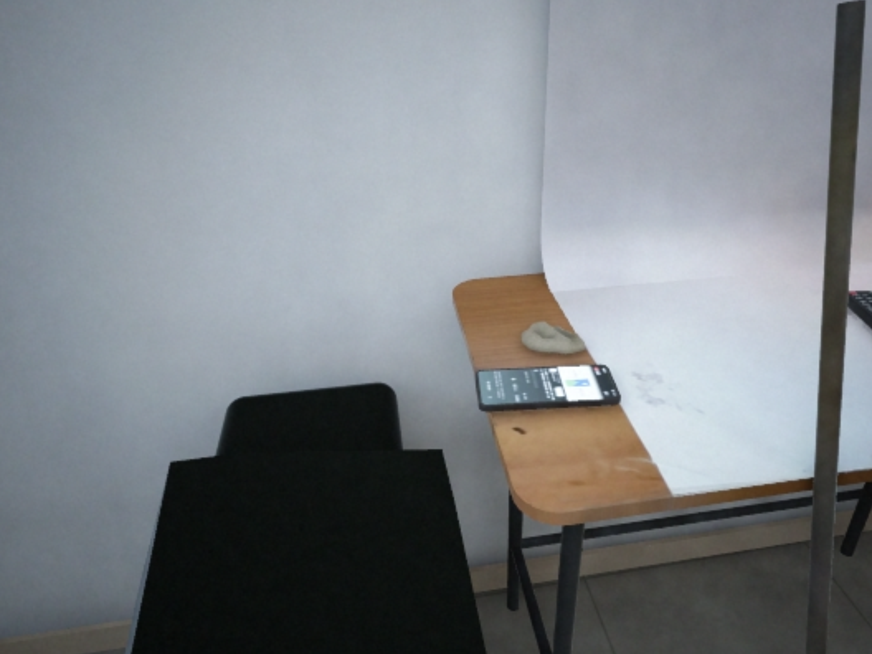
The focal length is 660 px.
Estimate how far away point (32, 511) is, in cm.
110.9
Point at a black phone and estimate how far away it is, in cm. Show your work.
Location: (489, 392)
Edges: (475, 391), (615, 384)
Apparent size = √((615 − 475)² + (391 − 384)²) = 140 px
Actual size ≈ 16.2 cm
Depth = focal length × actual size ÷ apparent size = 660 × 16.2 ÷ 140 = 76.4 cm
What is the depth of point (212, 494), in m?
0.672
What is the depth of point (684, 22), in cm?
90.0
